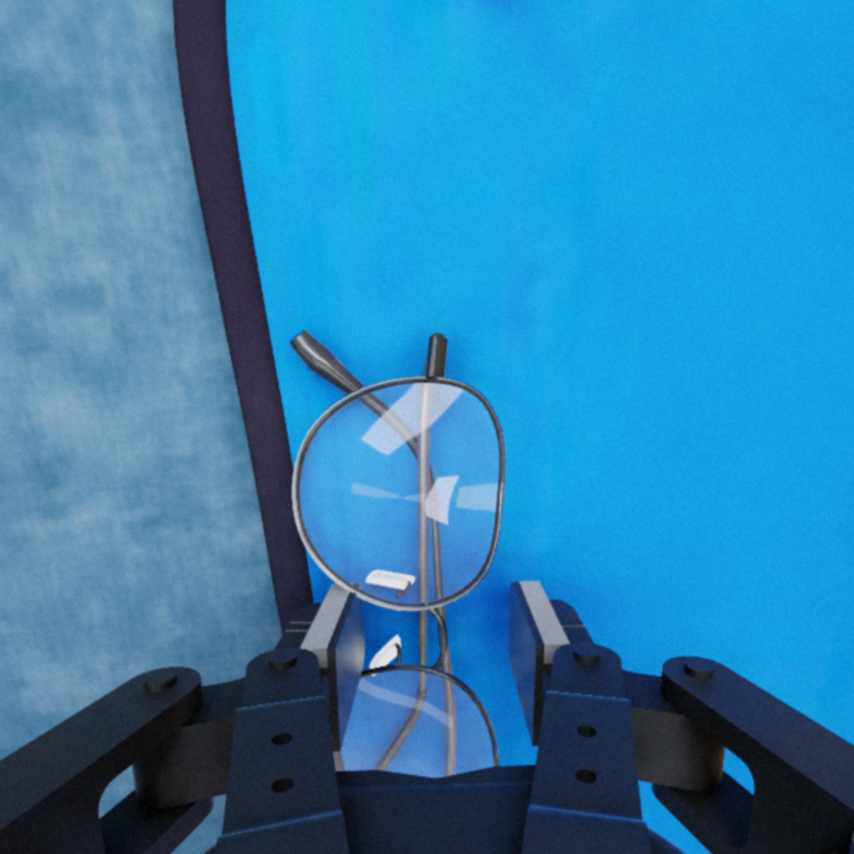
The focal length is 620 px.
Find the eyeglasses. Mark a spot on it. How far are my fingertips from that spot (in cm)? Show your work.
Where the fingertips would meet: at (436, 628), depth ≈ 15.0 cm
Eyeglasses: at (441, 485), depth ≈ 13.3 cm
Ahead = object depth − fingertip depth = 13.3 − 15.0 = -1.7 cm
Right of the fingertips ≈ 0.2 cm
Down from the fingertips ≈ -3.4 cm
Distance = √(ahead² + right² + down²) = √((-1.7)² + 0.2² + (-3.4)²) = 3.8 cm
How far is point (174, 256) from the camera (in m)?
0.12
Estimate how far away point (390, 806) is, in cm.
7.6
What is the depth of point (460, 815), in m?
0.07
